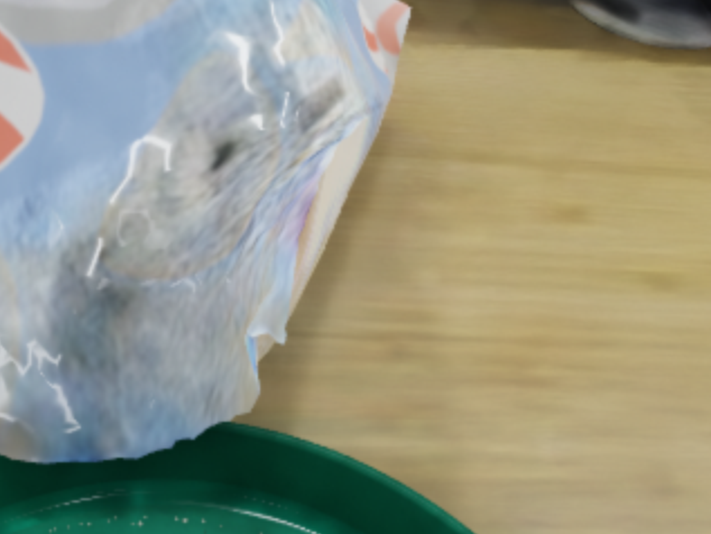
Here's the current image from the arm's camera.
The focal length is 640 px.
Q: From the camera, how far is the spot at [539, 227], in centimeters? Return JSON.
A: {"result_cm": 23.3}
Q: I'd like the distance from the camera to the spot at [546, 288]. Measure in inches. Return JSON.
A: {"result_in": 8.3}
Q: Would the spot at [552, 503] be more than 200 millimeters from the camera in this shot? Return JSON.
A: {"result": false}
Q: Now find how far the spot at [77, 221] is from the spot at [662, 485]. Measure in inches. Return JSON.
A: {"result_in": 6.1}
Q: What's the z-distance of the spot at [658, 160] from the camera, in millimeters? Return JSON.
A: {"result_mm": 275}
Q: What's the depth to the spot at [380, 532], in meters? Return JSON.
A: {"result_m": 0.134}
